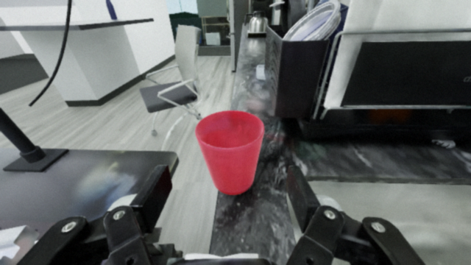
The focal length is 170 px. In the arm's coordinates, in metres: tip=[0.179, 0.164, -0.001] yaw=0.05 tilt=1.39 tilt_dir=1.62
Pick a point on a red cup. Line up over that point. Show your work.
Red cup: pixel (222, 152)
Going straight down, the gripper lands at: (232, 221)
Gap right in the picture ≈ -0.007 m
Gap up in the picture ≈ 0.024 m
Picture right, in the arm's axes = (cos(yaw), sin(yaw)) = (cos(0.05), sin(0.05)) = (0.999, 0.050)
Picture up, in the arm's axes = (-sin(yaw), cos(yaw)) = (-0.050, 0.999)
Move = gap right × picture right + gap up × picture up = -0.007 × (0.999, 0.050) + 0.024 × (-0.050, 0.999) = (-0.008, 0.024) m
Goal = tip + move = (0.179, 0.164) + (-0.008, 0.024) = (0.171, 0.188) m
Distance to move = √((-0.008)² + 0.024²) = 0.025 m
Lined up to begin with (within 0.02 m)? 0.025 ≥ 0.02, so no
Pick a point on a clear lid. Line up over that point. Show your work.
Clear lid: pixel (325, 18)
Going straight down, the gripper lands at: (232, 221)
Gap right in the picture ≈ 0.131 m
Gap up in the picture ≈ 0.185 m
Picture right, in the arm's axes = (cos(yaw), sin(yaw)) = (cos(0.05), sin(0.05)) = (0.999, 0.050)
Picture up, in the arm's axes = (-sin(yaw), cos(yaw)) = (-0.050, 0.999)
Move = gap right × picture right + gap up × picture up = 0.131 × (0.999, 0.050) + 0.185 × (-0.050, 0.999) = (0.122, 0.191) m
Goal = tip + move = (0.179, 0.164) + (0.122, 0.191) = (0.301, 0.355) m
Distance to move = √(0.122² + 0.191²) = 0.227 m
Lined up to begin with (within 0.02 m)? 0.227 ≥ 0.02, so no
